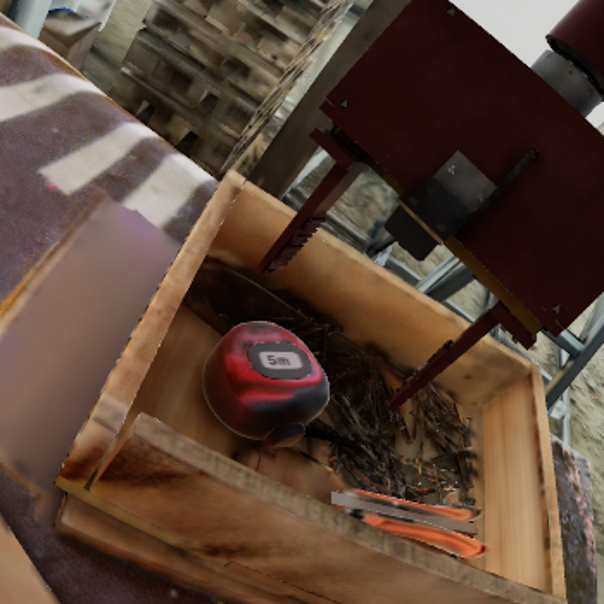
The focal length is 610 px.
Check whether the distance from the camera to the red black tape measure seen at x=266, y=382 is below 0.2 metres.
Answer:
No
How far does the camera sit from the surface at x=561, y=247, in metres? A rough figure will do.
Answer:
0.26 metres
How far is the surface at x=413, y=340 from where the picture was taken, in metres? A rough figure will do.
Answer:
0.50 metres
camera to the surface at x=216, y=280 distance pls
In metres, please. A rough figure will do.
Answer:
0.45 metres
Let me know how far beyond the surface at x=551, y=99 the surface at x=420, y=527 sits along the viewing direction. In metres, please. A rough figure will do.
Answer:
0.14 metres
